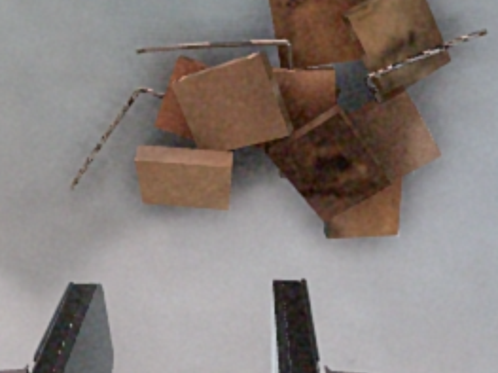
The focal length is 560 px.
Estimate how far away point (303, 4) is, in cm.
14.5
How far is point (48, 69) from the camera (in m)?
0.160
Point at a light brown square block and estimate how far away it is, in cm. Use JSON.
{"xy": [175, 175], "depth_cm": 16.2}
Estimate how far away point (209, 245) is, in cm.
19.1
